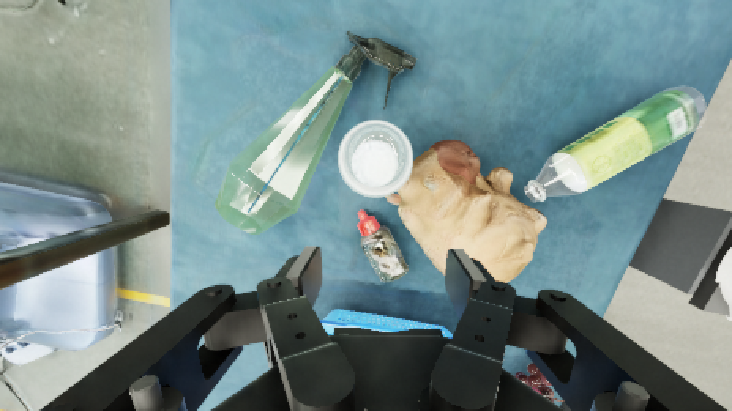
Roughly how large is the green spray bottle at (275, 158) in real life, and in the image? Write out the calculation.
Actual size ~ 19.2 cm
Edges: (244, 231), (306, 90)
Size in the image = sqrt((306 - 244)**2 + (231 - 90)**2) = 154 px
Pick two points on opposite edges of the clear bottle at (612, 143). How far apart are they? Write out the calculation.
Actual size ~ 6.5 cm
Edges: (602, 124), (627, 168)
Size in the image = sqrt((627 - 602)**2 + (168 - 124)**2) = 51 px
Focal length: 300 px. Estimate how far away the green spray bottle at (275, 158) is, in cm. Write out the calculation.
Distance = focal length * actual size / size in the image = 300 * 19.2 / 154 = 37.4 cm
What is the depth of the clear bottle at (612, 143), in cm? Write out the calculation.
Distance = focal length * actual size / size in the image = 300 * 6.5 / 51 = 38.2 cm
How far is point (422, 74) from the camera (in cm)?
38.9
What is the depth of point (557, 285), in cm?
47.9
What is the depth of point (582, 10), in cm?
36.9
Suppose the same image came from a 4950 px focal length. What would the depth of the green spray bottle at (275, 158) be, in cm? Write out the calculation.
Distance = focal length * actual size / size in the image = 4950 * 19.2 / 154 = 617.1 cm
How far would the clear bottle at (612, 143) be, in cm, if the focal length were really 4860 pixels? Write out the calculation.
Distance = focal length * actual size / size in the image = 4860 * 6.5 / 51 = 619.4 cm
